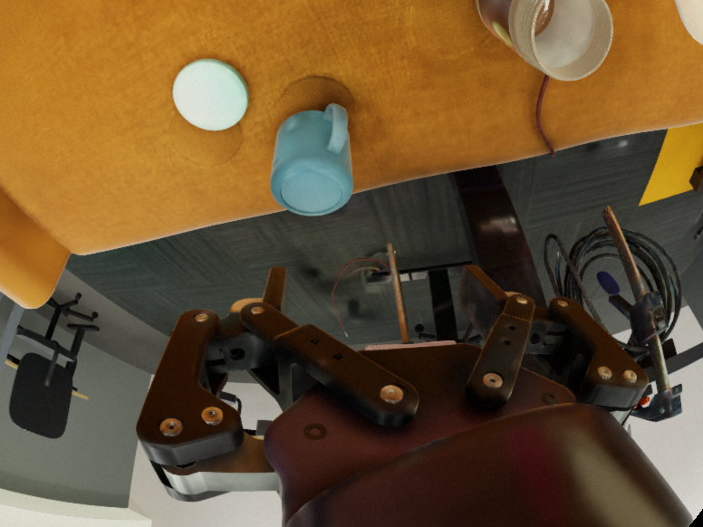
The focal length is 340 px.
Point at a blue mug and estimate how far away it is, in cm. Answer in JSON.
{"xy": [312, 146], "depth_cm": 30.7}
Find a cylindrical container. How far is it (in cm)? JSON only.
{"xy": [563, 33], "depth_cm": 20.9}
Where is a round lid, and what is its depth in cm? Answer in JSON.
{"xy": [205, 97], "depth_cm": 32.8}
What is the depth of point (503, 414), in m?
0.062
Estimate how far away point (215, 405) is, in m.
0.066
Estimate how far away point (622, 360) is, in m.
0.065
